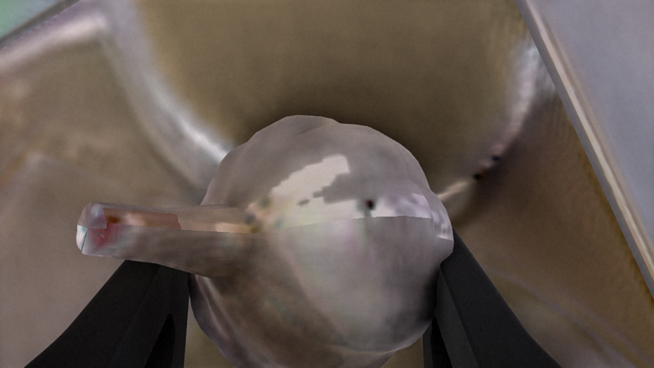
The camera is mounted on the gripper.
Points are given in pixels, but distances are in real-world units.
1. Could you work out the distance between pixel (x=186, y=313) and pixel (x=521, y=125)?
Roughly 6.3cm in a straight line.
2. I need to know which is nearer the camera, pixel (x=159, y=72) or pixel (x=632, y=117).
It's pixel (x=632, y=117).
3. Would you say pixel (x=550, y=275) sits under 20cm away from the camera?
Yes.
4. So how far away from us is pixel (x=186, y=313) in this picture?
Roughly 12.4cm.
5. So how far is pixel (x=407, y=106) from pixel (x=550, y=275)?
4.1cm or so.
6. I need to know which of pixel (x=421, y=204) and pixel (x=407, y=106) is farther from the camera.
Pixel (x=407, y=106).
